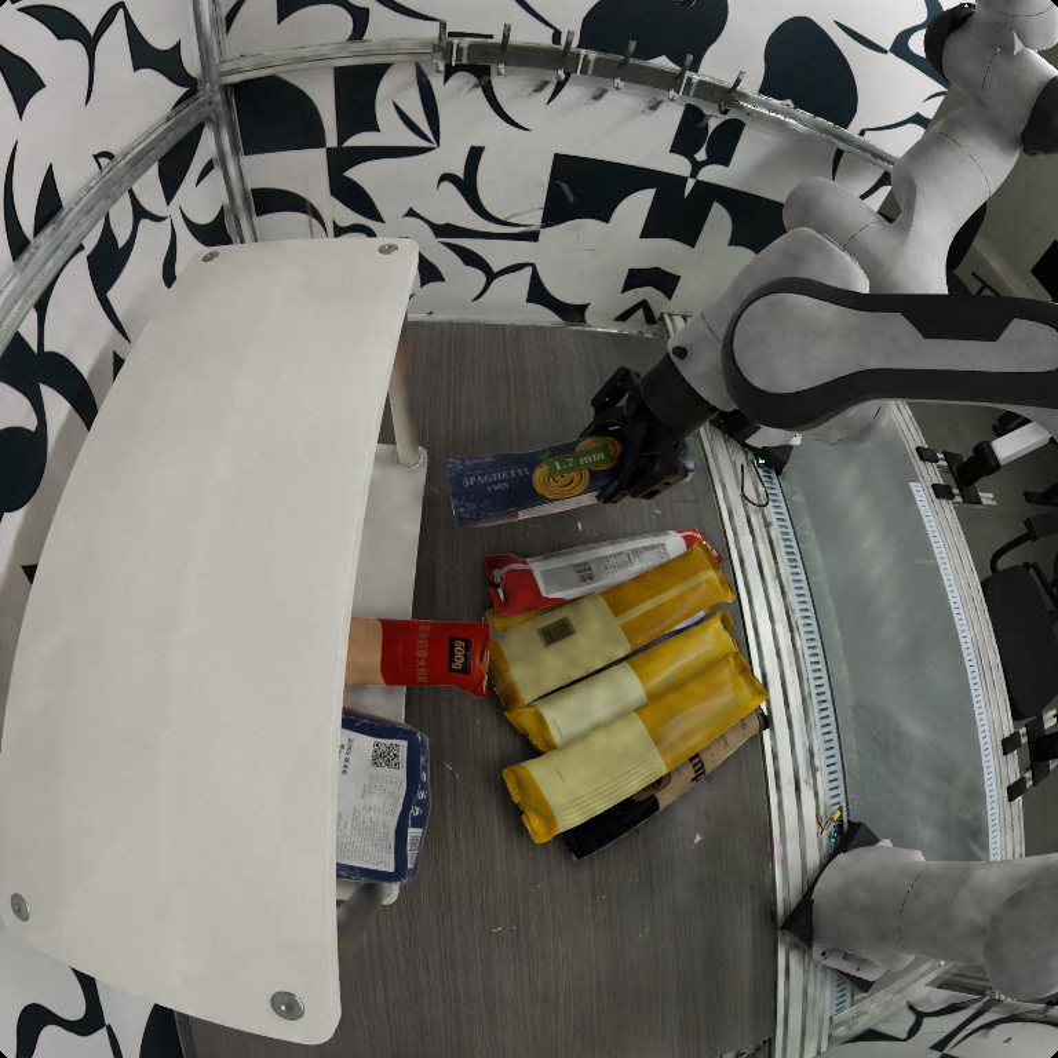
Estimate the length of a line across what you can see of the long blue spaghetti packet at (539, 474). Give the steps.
Real span: about 6.8 cm
Edges: (535, 450), (547, 513)
Apparent span = sqrt((547 - 535)^2 + (513 - 450)^2) = 64 px
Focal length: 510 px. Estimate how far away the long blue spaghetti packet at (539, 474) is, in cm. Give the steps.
Distance = focal length * real span / apparent span = 510 * 6.8 / 64 = 54.2 cm
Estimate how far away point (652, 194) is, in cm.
65.1
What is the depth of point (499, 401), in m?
0.73
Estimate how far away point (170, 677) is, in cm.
18.7
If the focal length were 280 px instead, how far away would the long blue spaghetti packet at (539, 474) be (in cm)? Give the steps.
Distance = focal length * real span / apparent span = 280 * 6.8 / 64 = 29.8 cm
